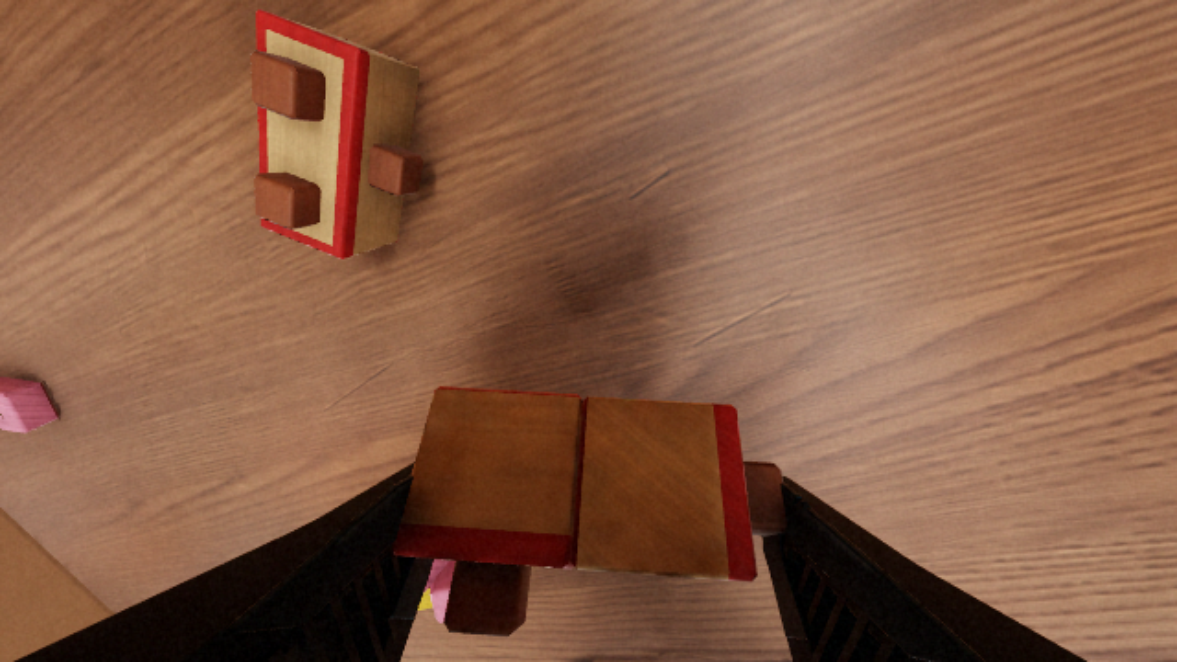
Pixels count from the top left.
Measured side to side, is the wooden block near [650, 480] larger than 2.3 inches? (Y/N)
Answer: N.
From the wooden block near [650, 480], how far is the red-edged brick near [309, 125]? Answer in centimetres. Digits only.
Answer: 13.8
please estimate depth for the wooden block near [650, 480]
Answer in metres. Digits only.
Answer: 0.076
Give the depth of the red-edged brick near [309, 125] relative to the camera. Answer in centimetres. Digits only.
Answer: 12.2
